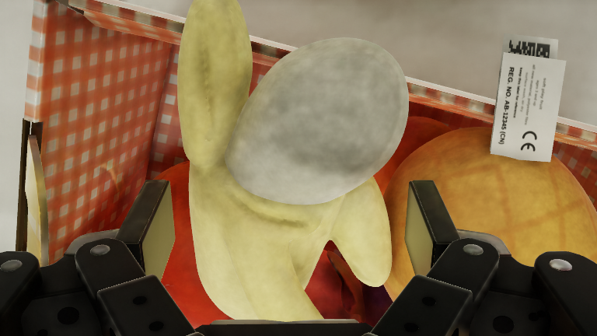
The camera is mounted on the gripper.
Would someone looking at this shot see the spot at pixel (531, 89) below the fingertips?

no

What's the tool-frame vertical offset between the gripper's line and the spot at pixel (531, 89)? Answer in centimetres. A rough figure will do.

3 up

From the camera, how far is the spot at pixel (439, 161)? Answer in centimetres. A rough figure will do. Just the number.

22

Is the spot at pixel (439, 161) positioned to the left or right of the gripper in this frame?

right

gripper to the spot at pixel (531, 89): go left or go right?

right

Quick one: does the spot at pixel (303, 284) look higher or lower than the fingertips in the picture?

lower

